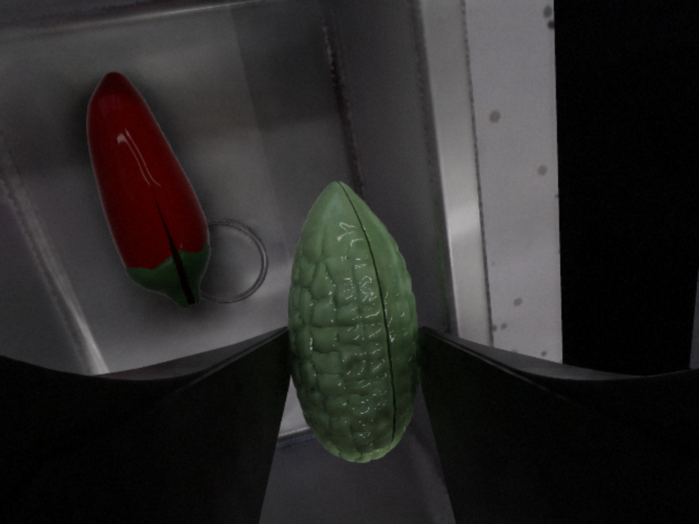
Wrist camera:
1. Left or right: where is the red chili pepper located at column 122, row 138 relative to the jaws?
Left.
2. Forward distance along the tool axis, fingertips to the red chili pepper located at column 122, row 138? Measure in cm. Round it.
4 centimeters.
